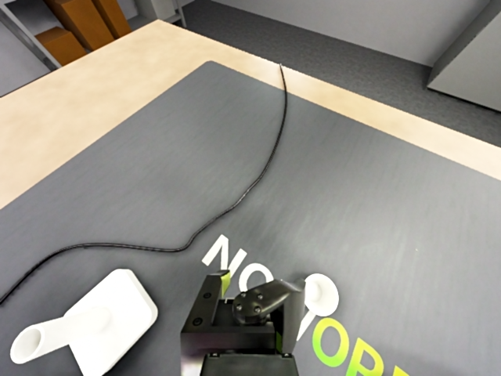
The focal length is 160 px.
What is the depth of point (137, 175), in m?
0.26
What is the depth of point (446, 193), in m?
0.25
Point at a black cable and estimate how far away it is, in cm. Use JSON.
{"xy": [200, 230], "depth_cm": 22.0}
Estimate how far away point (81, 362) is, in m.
0.16
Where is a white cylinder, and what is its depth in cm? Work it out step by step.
Location: (32, 338)
Endpoints: (54, 319), (65, 345)
Size in the image = √((65 - 54)² + (345 - 319)²) = 28 px
Physical size ≈ 2.2 cm
Distance from the camera = focal length × physical size / size in the image = 160 × 2.2 / 28 = 12.6 cm
